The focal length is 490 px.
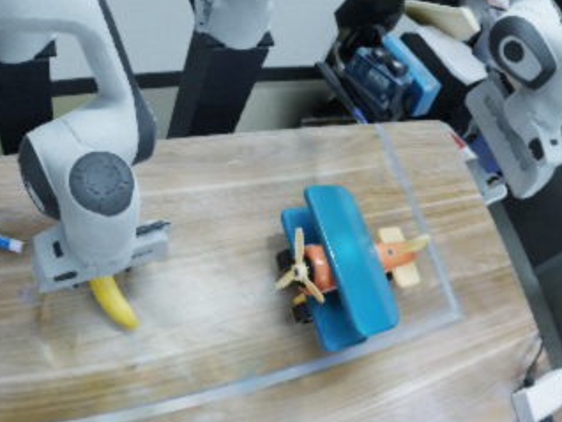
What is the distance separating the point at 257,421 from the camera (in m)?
0.723

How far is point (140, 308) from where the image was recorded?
2.438 ft

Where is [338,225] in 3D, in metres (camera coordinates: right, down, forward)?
(0.088, 0.022, 0.756)

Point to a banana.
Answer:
(110, 302)

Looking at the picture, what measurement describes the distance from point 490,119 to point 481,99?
0.120 ft

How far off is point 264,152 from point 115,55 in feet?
1.584

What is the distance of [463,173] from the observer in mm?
1132

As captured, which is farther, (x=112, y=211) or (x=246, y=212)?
(x=246, y=212)

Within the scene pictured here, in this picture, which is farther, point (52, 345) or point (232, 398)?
point (232, 398)

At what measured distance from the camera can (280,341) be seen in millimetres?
796

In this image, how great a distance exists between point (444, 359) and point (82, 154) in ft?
2.427

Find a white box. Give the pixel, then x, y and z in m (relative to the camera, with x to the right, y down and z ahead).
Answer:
(546, 387), at (0.550, 0.364, 0.876)

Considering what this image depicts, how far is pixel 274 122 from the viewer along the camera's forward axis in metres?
2.156

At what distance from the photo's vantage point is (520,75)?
24.61 inches

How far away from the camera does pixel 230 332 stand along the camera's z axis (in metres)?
0.775

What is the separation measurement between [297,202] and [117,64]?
0.494m

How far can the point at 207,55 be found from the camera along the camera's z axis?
1089 millimetres

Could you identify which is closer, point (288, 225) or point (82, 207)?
point (82, 207)

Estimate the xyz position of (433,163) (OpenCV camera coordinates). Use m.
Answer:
(0.357, -0.107, 1.112)
